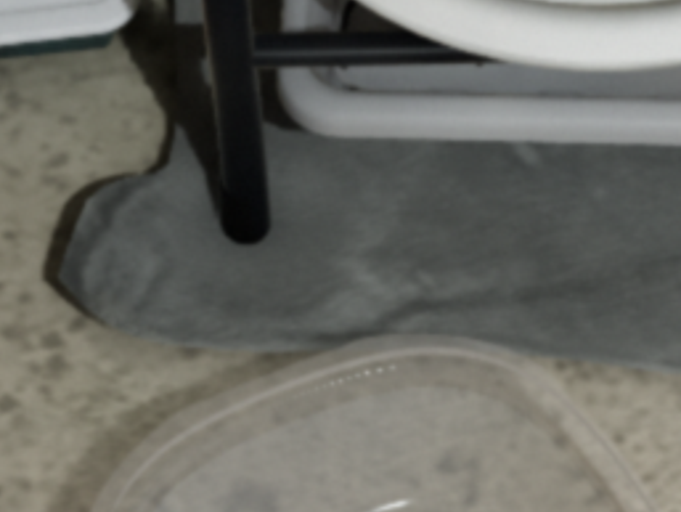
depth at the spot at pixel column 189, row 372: 6 ft
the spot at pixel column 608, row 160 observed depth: 6 ft
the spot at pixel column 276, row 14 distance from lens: 6 ft
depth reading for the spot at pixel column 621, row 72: 6 ft
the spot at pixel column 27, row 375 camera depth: 6 ft
